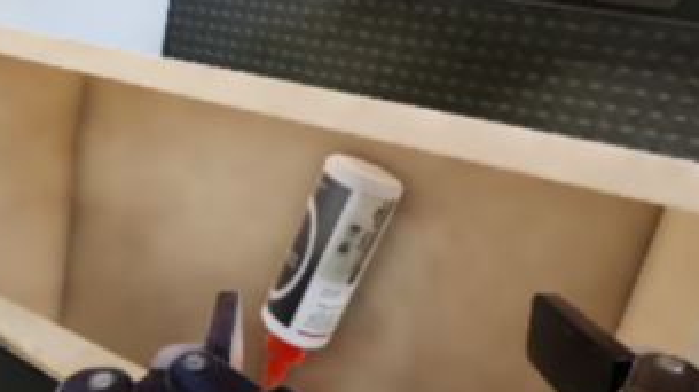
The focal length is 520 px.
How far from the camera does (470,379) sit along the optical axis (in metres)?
0.294

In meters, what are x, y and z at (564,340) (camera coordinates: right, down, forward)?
(0.054, 0.038, 0.147)

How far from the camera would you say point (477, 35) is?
85.0cm

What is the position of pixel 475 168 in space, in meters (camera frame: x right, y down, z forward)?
(0.060, -0.013, 0.281)

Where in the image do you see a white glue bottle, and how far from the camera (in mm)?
(308, 303), 273 mm

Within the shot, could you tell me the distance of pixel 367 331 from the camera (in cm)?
30.8

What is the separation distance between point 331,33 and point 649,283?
0.759 meters

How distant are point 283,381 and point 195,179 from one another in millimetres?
142

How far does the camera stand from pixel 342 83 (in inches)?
36.17

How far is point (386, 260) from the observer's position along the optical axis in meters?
0.300

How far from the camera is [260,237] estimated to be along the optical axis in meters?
0.322

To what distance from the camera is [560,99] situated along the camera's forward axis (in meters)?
0.829

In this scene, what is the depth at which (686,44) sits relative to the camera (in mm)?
780

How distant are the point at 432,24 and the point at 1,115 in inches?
27.57
